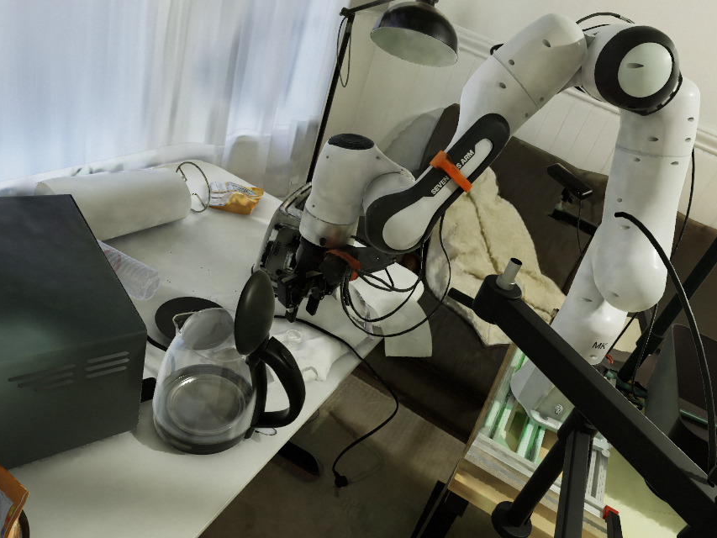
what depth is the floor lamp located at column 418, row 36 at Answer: 1.267 metres.
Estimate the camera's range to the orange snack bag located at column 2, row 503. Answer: 0.557 metres.
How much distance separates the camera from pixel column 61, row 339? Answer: 0.647 metres.
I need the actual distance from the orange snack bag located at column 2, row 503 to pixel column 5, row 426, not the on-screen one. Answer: 0.121 metres.
